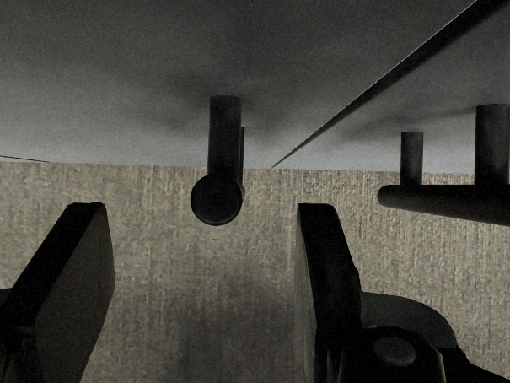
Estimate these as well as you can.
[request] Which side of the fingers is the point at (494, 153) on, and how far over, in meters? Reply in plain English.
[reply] The left-right offset of the point at (494, 153) with respect to the end effector is 0.08 meters to the right.
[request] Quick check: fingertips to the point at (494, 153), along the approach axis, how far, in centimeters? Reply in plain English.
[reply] Along the gripper's pointing direction, the point at (494, 153) lies ahead of the fingertips by 5 centimeters.
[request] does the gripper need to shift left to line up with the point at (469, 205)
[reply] no
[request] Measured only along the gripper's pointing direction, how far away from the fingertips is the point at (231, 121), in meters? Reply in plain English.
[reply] The forward distance from the fingertips along the tool axis to the point at (231, 121) is 0.05 meters.
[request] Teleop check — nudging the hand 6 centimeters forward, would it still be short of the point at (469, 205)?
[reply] no
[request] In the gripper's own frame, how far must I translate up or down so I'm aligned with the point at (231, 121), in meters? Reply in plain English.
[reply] The up/down move of the end effector in its own frame that lines it up with the point at (231, 121) is 0.01 meters up.
